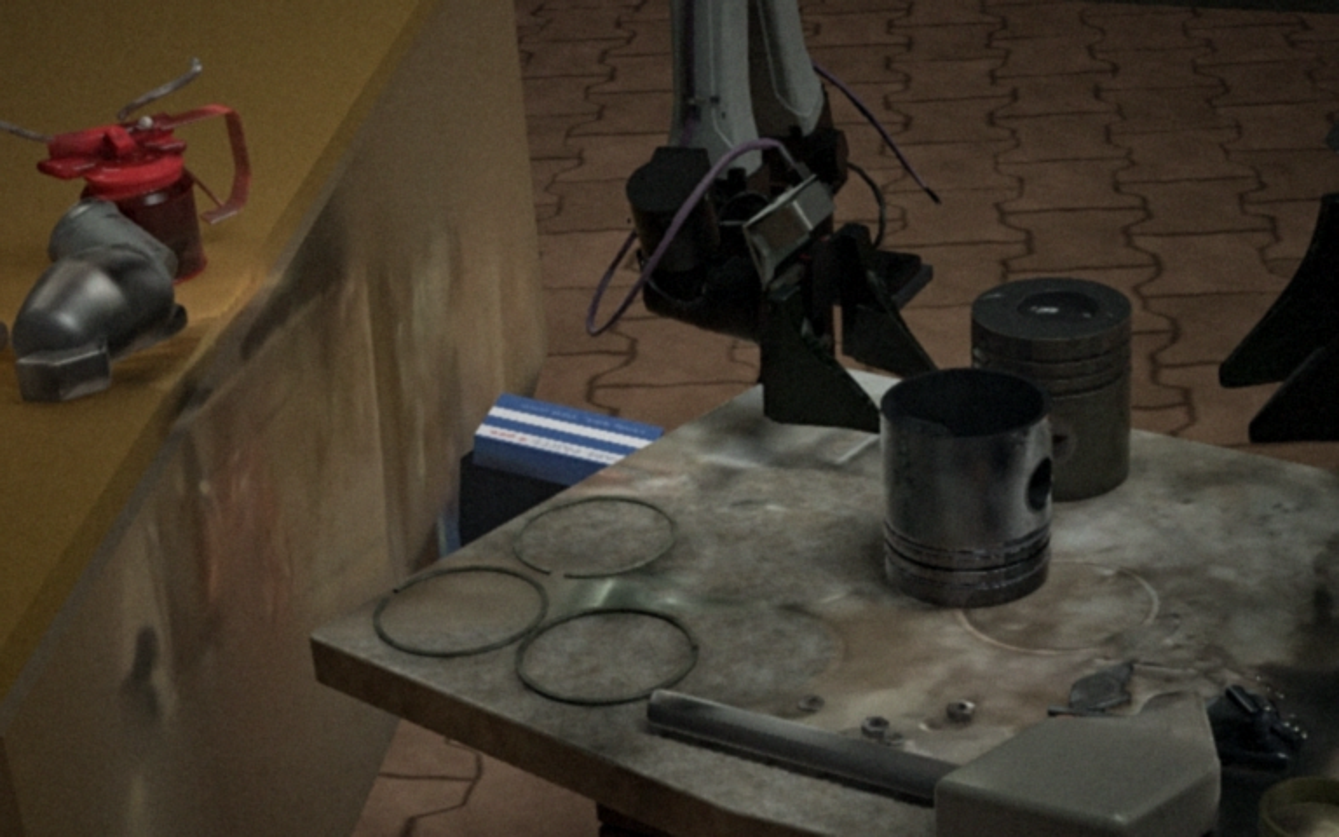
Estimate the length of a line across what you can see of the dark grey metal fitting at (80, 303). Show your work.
Physical span ≈ 13.1 cm
Edges: (16, 354), (160, 242)
Span in the image = √((160 − 16)² + (354 − 242)²) = 182 px
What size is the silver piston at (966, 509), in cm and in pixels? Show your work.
Physical span ≈ 15.6 cm
Edges: (965, 368), (968, 608)
Span in the image = √((968 − 965)² + (608 − 368)²) = 240 px
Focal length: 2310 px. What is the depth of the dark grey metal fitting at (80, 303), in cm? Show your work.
Depth = focal length × physical span / span in the image = 2310 × 13.1 / 182 = 166.3 cm
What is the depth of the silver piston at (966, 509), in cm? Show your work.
Depth = focal length × physical span / span in the image = 2310 × 15.6 / 240 = 150.2 cm
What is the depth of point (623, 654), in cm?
142.0
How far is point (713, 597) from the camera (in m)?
1.475
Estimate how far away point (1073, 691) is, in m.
1.337
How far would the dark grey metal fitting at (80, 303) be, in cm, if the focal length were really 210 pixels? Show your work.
Depth = focal length × physical span / span in the image = 210 × 13.1 / 182 = 15.1 cm
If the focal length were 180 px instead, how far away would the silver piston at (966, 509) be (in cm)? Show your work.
Depth = focal length × physical span / span in the image = 180 × 15.6 / 240 = 11.7 cm
